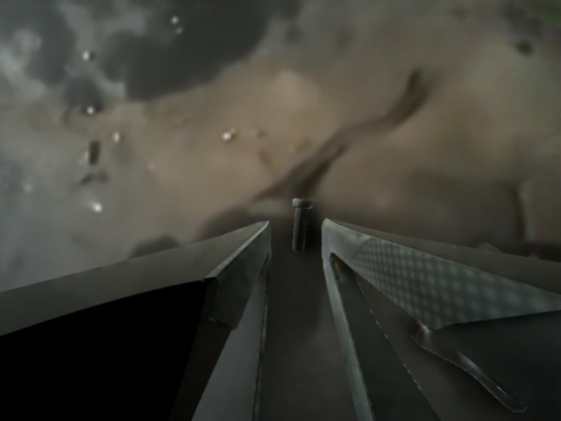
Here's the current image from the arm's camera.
1. Tell me the distance from the viewpoint to the bolt at pixel [298, 203].
[1] 0.12 m
[2] 0.08 m
2
2. Determine the distance from pixel [487, 381] to the bolt at pixel [298, 203].
[1] 0.11 m
[2] 0.22 m
1
3. Is pixel [258, 333] in front of pixel [487, 381], as seen from the camera?
[1] Yes
[2] No
1
4. how far pixel [429, 296] from pixel [343, 342]
[1] 0.08 m
[2] 0.02 m
[3] 0.04 m
3
